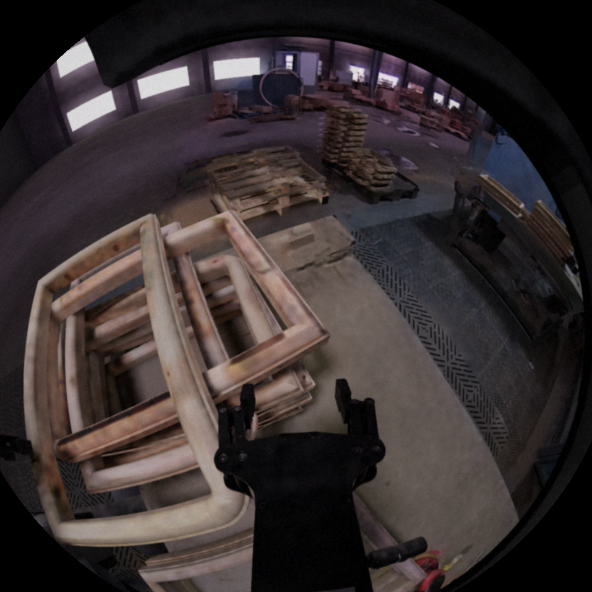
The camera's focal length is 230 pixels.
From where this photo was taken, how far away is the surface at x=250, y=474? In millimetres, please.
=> 85 millimetres.
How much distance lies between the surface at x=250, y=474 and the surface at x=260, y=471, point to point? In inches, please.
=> 0.2 inches.
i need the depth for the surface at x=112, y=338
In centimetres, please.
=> 40.0 centimetres.
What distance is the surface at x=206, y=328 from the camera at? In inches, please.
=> 12.3 inches.
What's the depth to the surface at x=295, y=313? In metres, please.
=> 0.290 metres.
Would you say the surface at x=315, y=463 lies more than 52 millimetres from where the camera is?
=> Yes.
